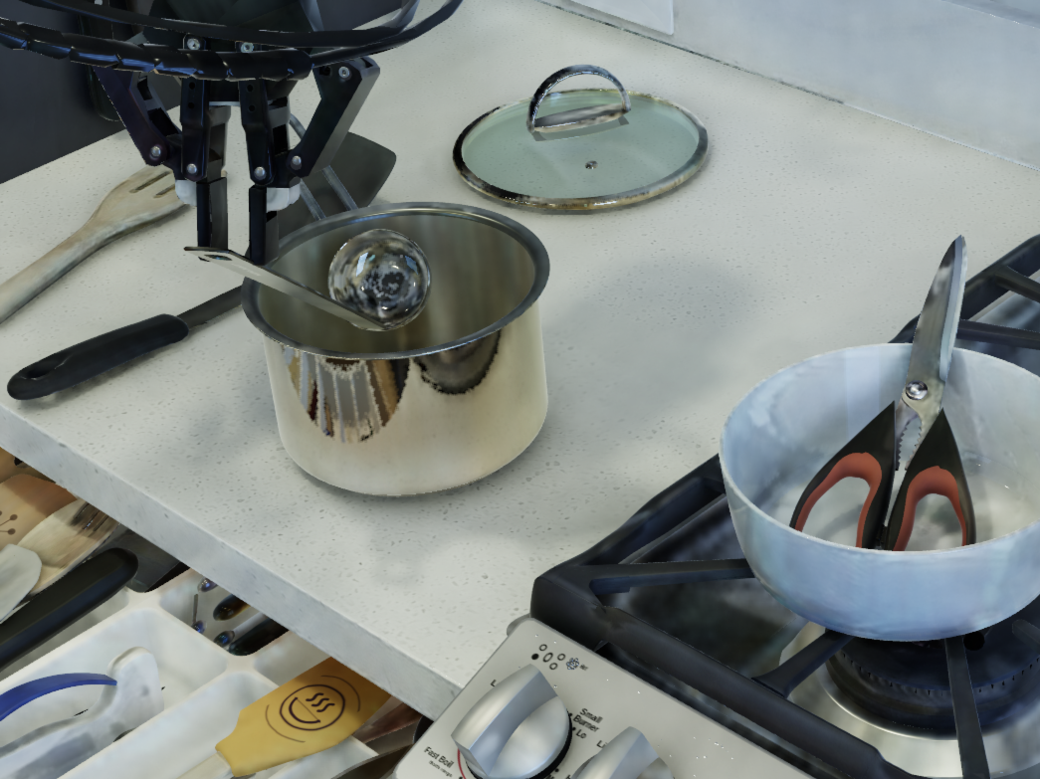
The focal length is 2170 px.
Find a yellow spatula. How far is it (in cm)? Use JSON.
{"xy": [324, 720], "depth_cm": 121.8}
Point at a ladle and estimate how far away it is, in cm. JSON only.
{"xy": [382, 270], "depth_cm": 125.8}
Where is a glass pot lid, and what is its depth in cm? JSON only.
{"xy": [653, 151], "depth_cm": 150.4}
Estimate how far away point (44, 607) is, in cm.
131.6
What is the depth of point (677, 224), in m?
1.454
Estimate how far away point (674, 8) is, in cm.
166.5
